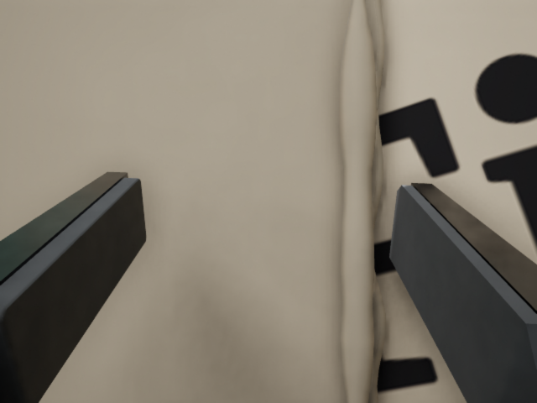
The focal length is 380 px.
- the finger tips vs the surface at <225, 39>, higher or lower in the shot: lower
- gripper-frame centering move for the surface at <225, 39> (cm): left by 1.2; up by 3.4
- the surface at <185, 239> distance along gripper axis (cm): 1.4
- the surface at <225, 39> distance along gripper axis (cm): 3.7
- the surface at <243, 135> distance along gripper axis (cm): 2.3
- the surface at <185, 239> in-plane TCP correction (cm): left by 2.1; down by 1.3
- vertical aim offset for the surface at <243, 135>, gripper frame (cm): up by 1.1
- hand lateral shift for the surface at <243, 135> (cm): left by 0.6
